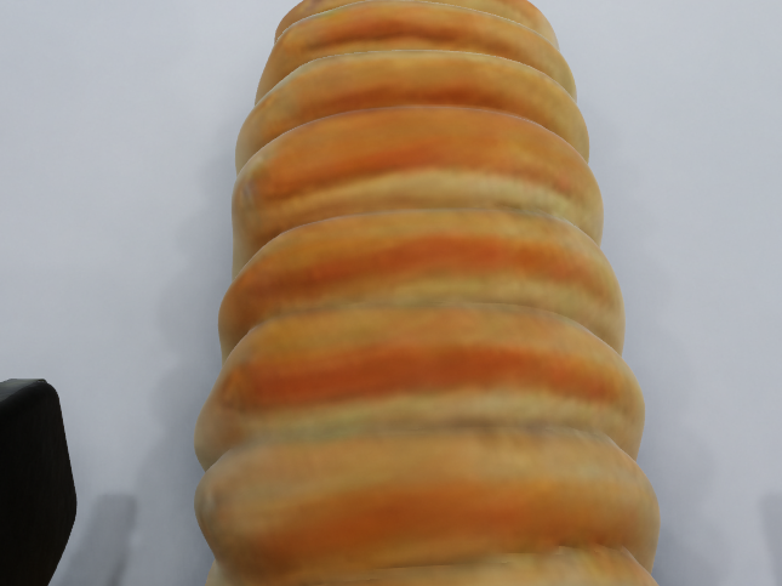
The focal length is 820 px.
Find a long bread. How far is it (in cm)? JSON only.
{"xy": [464, 381], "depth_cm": 10.1}
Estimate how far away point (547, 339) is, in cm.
10.6
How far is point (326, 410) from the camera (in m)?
0.100
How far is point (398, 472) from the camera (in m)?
0.093
